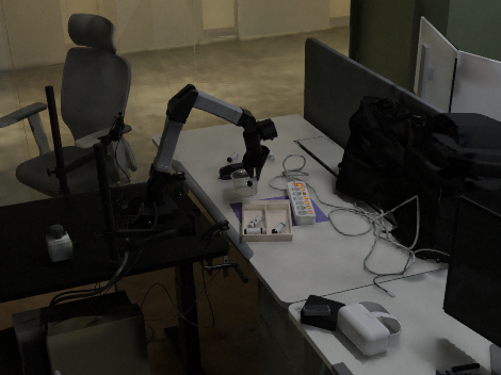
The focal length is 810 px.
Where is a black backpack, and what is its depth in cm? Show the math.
Pixel: (378, 144)
Endpoints: (356, 199), (396, 99)
Size in pixels = sqrt((396 - 356)**2 + (199 - 99)**2) = 108 px
Real size ~ 41.6 cm
Depth = focal length * real size / size in pixels = 810 * 41.6 / 108 = 312.0 cm
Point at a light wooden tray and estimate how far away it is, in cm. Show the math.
Pixel: (269, 211)
Endpoints: (241, 220), (290, 220)
Size in pixels = 290 - 241 = 49 px
Real size ~ 18.5 cm
Depth = focal length * real size / size in pixels = 810 * 18.5 / 49 = 305.8 cm
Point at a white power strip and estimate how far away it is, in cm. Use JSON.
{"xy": [296, 192], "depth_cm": 321.4}
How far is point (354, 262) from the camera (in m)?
2.81
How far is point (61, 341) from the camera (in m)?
2.88
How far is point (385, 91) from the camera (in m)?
3.26
